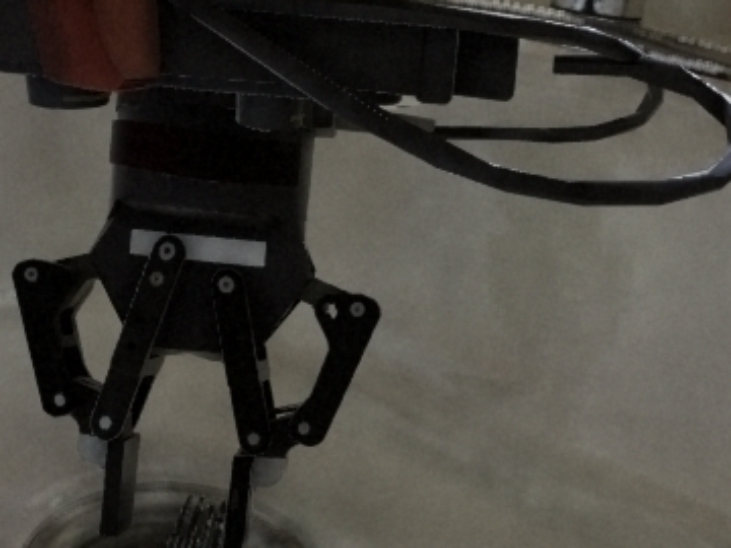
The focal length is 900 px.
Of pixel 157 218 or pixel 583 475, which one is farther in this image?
pixel 583 475

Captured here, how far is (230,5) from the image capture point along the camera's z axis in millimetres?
232

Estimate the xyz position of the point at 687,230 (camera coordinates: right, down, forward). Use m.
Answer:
(0.135, -0.018, 0.390)

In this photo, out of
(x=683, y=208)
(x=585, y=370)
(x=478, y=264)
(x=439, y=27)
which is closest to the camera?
(x=439, y=27)

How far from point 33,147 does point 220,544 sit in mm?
262

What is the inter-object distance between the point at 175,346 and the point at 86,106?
0.101 metres

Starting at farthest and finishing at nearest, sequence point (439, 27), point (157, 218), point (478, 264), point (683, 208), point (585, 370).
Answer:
point (478, 264)
point (585, 370)
point (683, 208)
point (157, 218)
point (439, 27)

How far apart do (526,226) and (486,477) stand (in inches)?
4.73

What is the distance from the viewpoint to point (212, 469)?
40.3 cm

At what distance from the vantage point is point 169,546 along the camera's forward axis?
36.0 cm

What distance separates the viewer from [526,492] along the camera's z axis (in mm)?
415

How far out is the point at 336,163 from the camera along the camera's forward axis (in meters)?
0.496

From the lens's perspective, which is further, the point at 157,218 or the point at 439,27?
the point at 157,218

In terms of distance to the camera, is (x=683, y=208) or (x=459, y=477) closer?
(x=683, y=208)

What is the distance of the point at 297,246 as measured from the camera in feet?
1.084

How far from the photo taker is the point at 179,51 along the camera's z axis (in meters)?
0.244

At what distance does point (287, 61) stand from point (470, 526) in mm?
243

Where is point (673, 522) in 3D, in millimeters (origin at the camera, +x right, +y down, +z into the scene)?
(133, 108, 390)

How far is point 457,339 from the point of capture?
1.501ft

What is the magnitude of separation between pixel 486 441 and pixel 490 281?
78 mm

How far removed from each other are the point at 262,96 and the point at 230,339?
10.1cm

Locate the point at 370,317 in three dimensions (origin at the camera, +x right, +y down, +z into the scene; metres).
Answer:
(0.002, 0.016, 0.325)

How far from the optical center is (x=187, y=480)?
39.6 cm
